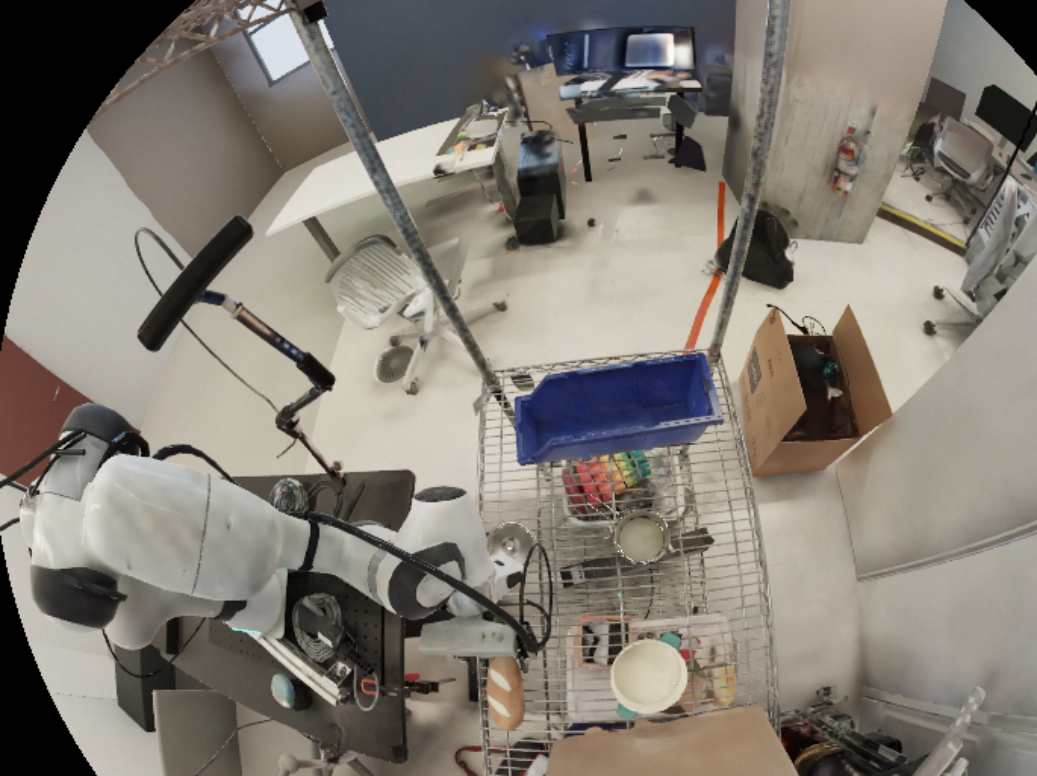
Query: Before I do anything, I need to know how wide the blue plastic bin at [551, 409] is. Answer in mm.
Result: 161 mm
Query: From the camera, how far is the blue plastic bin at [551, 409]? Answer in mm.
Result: 786 mm
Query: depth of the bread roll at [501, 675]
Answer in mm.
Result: 591 mm
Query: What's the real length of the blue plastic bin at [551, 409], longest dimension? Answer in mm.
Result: 371 mm
